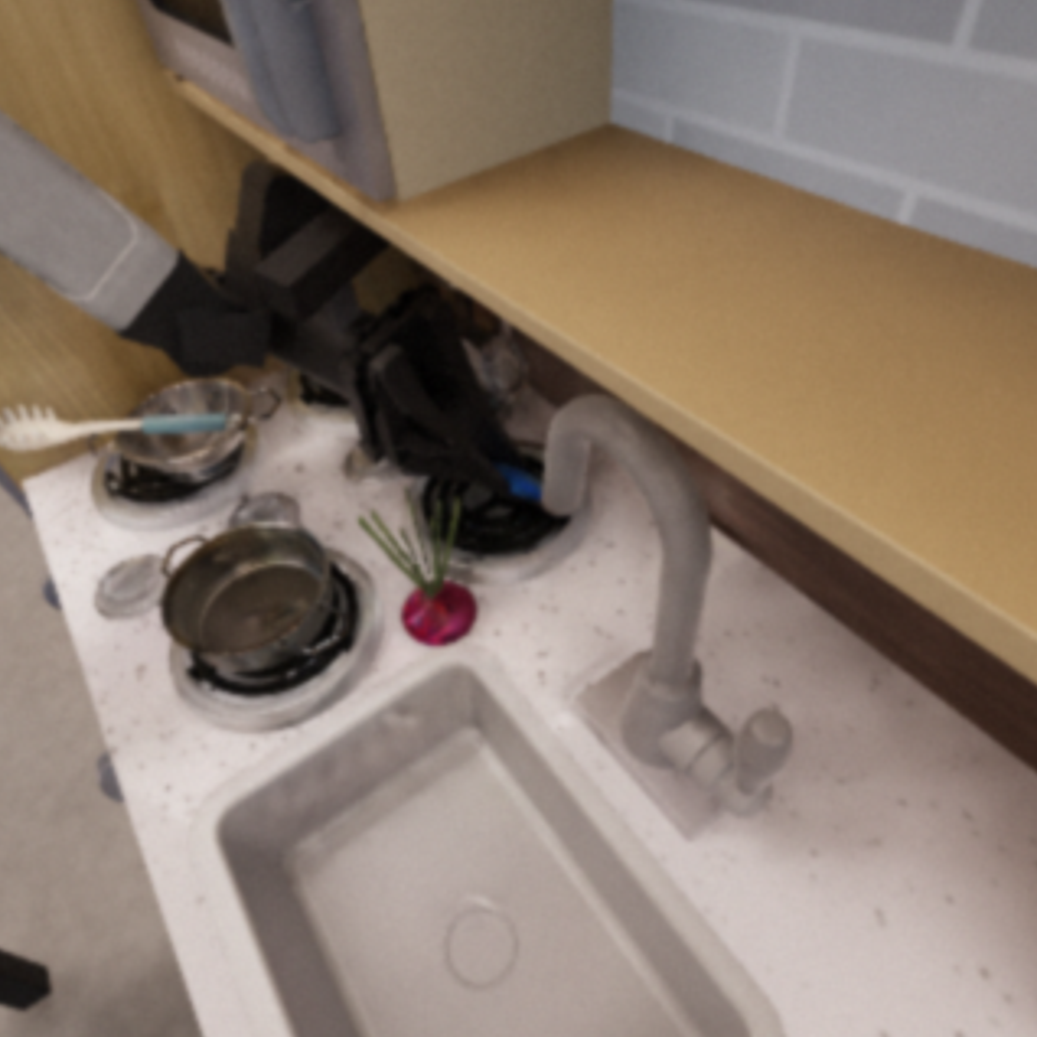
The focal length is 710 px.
Q1. What's the distance to the stove knob at column 138, row 572 from the camera position?
(A) 47.7 centimeters
(B) 104.2 centimeters
(C) 227.5 centimeters
A1. (A)

Q2. What's the distance to the purple onion at column 432, row 608 from the camera position?
(A) 11.1 centimeters
(B) 21.7 centimeters
(C) 42.8 centimeters
(D) 84.1 centimeters
A2. (C)

Q3. What's the distance to the silver colander at column 194, row 458 from the camera position?
(A) 25.9 centimeters
(B) 48.8 centimeters
(C) 91.7 centimeters
A3. (B)

Q4. What's the distance to the faucet at column 666, row 467 from the camera position?
(A) 24.4 centimeters
(B) 51.4 centimeters
(C) 35.4 centimeters
(D) 16.8 centimeters
A4. (A)

Q5. What's the distance to the silver pot at column 275, row 611 from the camera position?
(A) 30.0 centimeters
(B) 43.6 centimeters
A5. (B)

